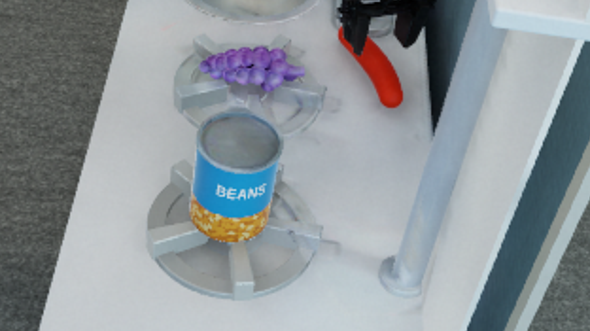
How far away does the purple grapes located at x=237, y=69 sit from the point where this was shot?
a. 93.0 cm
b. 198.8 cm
a. 93.0 cm
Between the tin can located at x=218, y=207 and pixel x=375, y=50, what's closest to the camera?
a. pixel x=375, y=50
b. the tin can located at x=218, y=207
b. the tin can located at x=218, y=207
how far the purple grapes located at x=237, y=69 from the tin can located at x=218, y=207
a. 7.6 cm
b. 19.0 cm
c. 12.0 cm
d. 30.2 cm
b. 19.0 cm
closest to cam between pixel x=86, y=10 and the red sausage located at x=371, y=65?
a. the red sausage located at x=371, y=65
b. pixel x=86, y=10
a. the red sausage located at x=371, y=65
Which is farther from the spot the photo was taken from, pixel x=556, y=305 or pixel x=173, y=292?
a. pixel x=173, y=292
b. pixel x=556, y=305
b. pixel x=556, y=305
